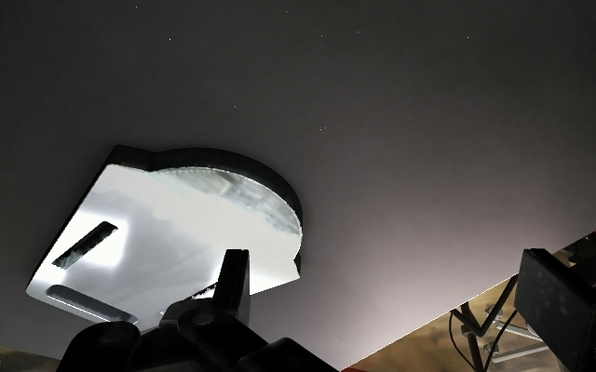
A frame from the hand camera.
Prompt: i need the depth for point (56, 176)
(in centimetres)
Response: Approximately 36 cm

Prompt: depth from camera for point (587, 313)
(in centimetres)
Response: Approximately 12 cm

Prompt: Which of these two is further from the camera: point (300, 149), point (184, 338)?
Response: Point (300, 149)

